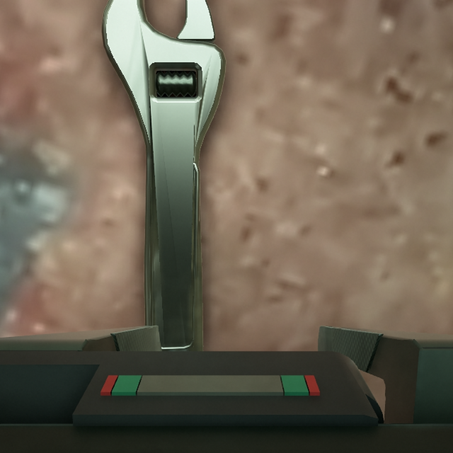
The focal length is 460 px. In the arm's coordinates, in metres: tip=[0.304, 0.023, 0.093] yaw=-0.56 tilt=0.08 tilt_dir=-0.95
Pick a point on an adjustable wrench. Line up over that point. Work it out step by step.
Adjustable wrench: pixel (170, 218)
Where the gripper would land: (231, 310)
Offset right in the picture ≈ -0.024 m
Offset up in the picture ≈ 0.042 m
Picture right, in the arm's axes = (cos(yaw), sin(yaw)) = (cos(-0.56), sin(-0.56)) = (0.847, -0.531)
Picture up, in the arm's axes = (-sin(yaw), cos(yaw)) = (0.531, 0.847)
Move = offset right × picture right + offset up × picture up = -0.024 × (0.847, -0.531) + 0.042 × (0.531, 0.847) = (0.002, 0.048) m
Goal = tip + move = (0.304, 0.023) + (0.002, 0.048) = (0.306, 0.071) m
Length of the move = √(0.002² + 0.048²) = 0.048 m
Already lined up (within 0.02 m)? 0.048 ≥ 0.02, so no
